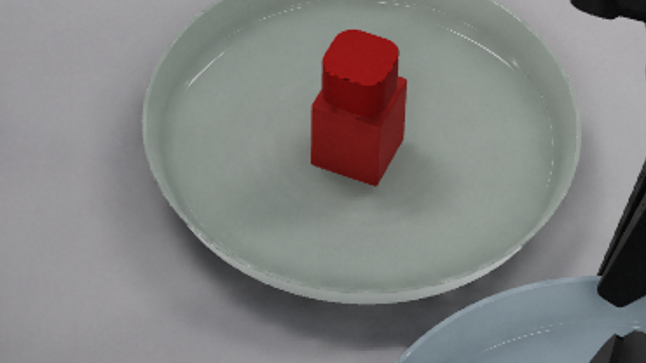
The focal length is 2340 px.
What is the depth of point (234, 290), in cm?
93.1
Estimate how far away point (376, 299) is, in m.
0.912
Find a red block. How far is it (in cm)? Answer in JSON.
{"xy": [357, 145], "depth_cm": 94.8}
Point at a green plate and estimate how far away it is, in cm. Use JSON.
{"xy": [247, 116], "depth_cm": 98.6}
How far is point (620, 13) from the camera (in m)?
0.760
